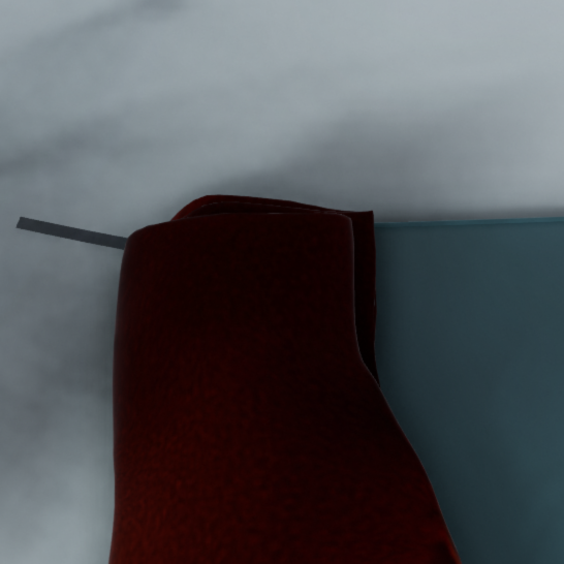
[INFO] lens-to-spot at pixel (x=446, y=545) distance: 101 mm
[INFO] the spot at pixel (x=227, y=471) z distance from camera: 101 mm
[INFO] larger camera distance the dark red cloth at pixel (x=253, y=500) or the spot at pixel (x=22, y=108): the spot at pixel (x=22, y=108)
[INFO] the spot at pixel (x=0, y=538) depth (from camera): 133 mm
